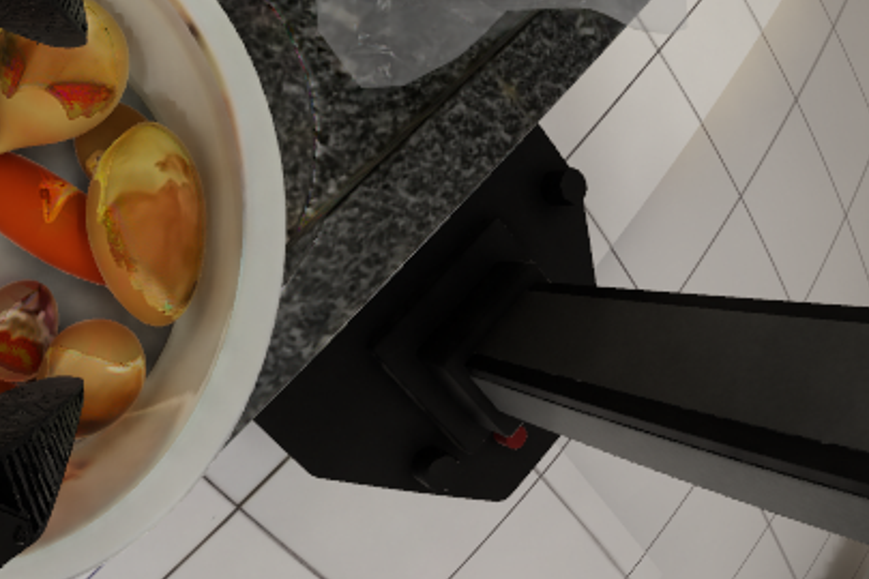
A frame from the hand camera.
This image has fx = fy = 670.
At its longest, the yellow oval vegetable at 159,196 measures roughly 8 cm.
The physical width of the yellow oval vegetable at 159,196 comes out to 4 cm.
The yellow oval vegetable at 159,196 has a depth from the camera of 23 cm.
